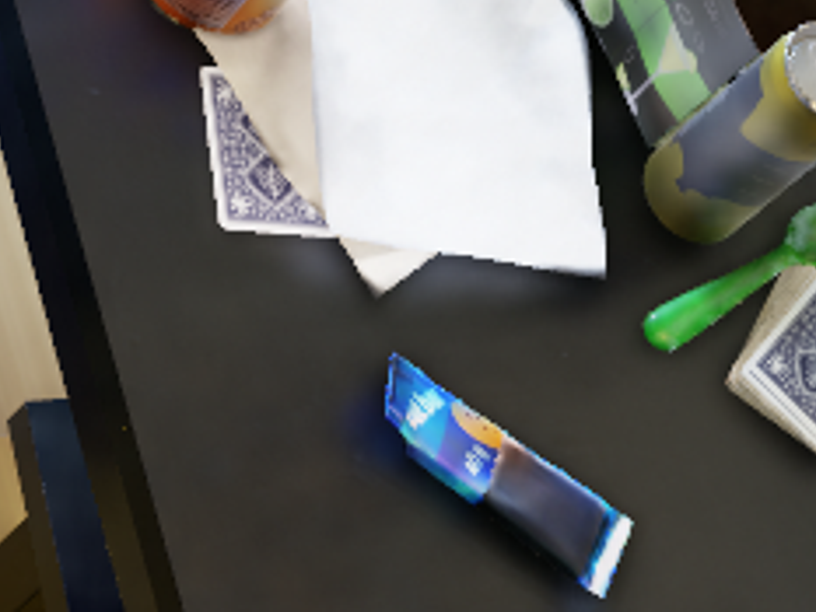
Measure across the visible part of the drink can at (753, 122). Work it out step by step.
True size ≈ 5.7 cm
Endpoints: (725, 89), (801, 176)
Apparent size = √((801 - 725)² + (176 - 89)²) = 116 px
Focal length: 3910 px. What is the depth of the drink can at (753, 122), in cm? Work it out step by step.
Depth = focal length · true size / apparent size = 3910 · 5.7 / 116 = 192.1 cm
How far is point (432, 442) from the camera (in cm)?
185.3
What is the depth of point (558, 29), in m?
2.001
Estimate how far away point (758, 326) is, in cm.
198.4
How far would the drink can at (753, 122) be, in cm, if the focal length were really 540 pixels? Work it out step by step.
Depth = focal length · true size / apparent size = 540 · 5.7 / 116 = 26.5 cm
